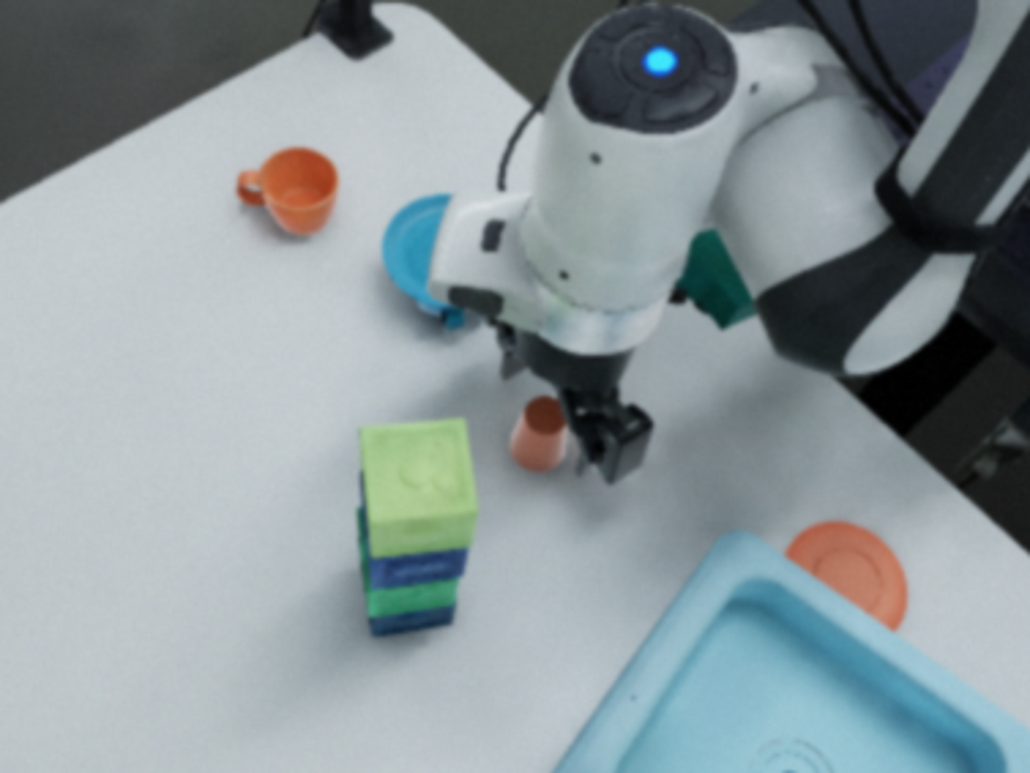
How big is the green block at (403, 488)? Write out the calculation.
Real span ≈ 5.5 cm
Edges: (363, 492), (475, 481)
Apparent span = √((475 - 363)² + (492 - 481)²) = 113 px
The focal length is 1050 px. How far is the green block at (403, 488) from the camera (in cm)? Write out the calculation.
Depth = focal length × real span / apparent span = 1050 × 5.5 / 113 = 51.1 cm
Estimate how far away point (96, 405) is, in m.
0.733
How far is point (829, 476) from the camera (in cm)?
81.4
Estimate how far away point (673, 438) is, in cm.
80.4
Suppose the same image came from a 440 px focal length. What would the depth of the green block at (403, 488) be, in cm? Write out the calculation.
Depth = focal length × real span / apparent span = 440 × 5.5 / 113 = 21.4 cm
